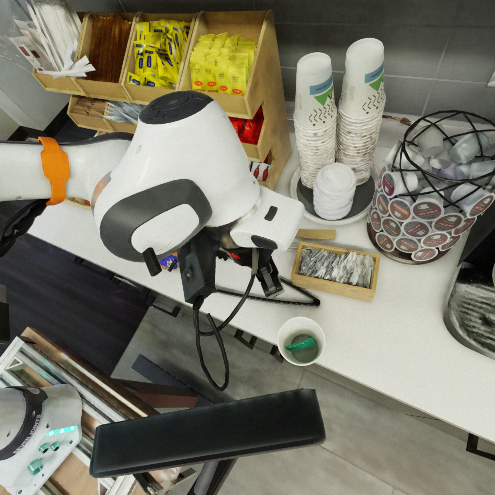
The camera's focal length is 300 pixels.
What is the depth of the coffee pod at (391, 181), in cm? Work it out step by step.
Actual span ≈ 4.5 cm
Opposite edges: (388, 171), (396, 194)
Span in pixels = √((396 − 388)² + (194 − 171)²) = 24 px
Depth = focal length × actual span / span in pixels = 300 × 4.5 / 24 = 56.2 cm
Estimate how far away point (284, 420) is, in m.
0.205
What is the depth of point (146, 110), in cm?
27.8
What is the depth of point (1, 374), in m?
0.799
